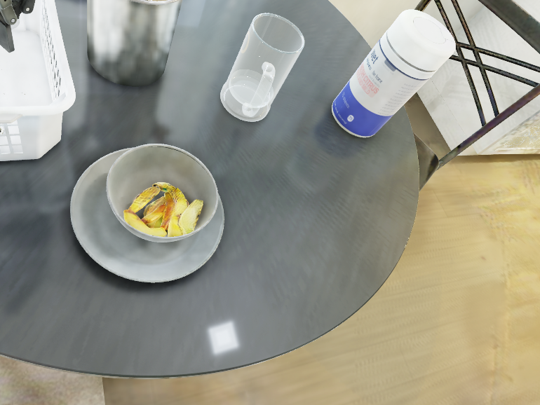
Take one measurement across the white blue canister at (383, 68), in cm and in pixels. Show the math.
True size ≈ 10.5 cm
Opposite edges: (368, 54), (413, 95)
Size in pixels = √((413 - 368)² + (95 - 54)²) = 61 px
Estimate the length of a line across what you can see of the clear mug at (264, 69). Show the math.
True size ≈ 8.4 cm
Opposite edges: (237, 56), (284, 79)
Size in pixels = √((284 - 237)² + (79 - 56)²) = 52 px
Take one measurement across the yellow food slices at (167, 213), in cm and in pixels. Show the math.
True size ≈ 8.4 cm
Opposite edges: (135, 197), (194, 227)
Size in pixels = √((194 - 135)² + (227 - 197)²) = 66 px
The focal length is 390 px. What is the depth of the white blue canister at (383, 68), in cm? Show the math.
Distance = focal length · true size / size in pixels = 390 · 10.5 / 61 = 67.1 cm
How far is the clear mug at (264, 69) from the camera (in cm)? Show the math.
Distance = focal length · true size / size in pixels = 390 · 8.4 / 52 = 63.0 cm
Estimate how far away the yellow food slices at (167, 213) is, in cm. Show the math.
Distance = focal length · true size / size in pixels = 390 · 8.4 / 66 = 49.6 cm
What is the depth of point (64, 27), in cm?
65.7
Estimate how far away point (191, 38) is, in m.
0.750
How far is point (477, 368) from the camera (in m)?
1.526
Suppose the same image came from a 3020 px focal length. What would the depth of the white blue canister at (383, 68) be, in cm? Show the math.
Distance = focal length · true size / size in pixels = 3020 · 10.5 / 61 = 519.8 cm
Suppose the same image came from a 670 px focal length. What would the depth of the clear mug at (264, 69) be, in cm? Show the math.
Distance = focal length · true size / size in pixels = 670 · 8.4 / 52 = 108.2 cm
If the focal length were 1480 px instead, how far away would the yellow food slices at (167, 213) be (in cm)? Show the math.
Distance = focal length · true size / size in pixels = 1480 · 8.4 / 66 = 188.4 cm
